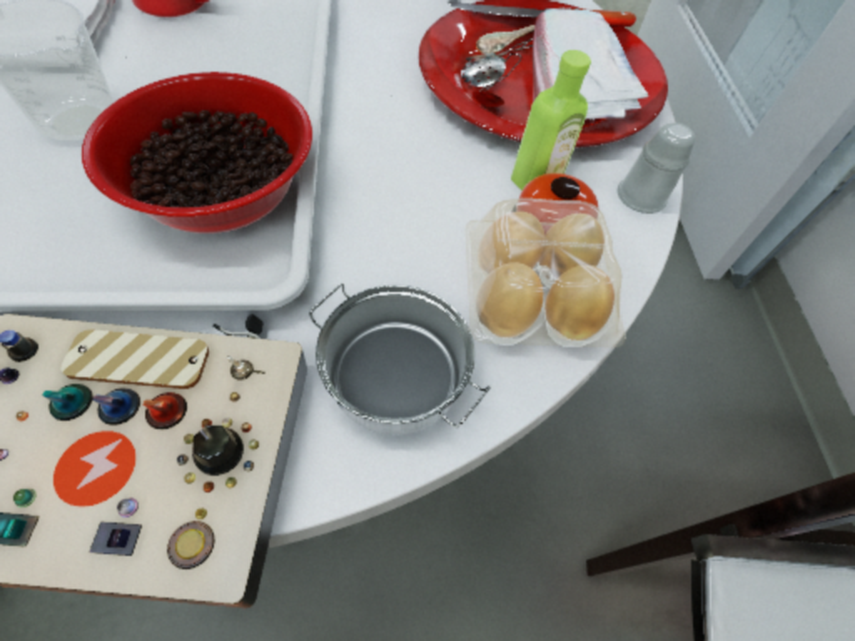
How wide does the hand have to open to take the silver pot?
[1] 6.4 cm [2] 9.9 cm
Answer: [2]
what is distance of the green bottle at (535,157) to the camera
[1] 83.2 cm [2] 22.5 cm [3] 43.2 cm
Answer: [3]
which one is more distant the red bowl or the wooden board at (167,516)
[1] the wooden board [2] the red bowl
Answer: [2]
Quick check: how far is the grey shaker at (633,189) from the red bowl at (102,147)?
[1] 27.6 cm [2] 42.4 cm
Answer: [2]
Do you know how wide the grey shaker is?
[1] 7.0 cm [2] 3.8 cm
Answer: [2]
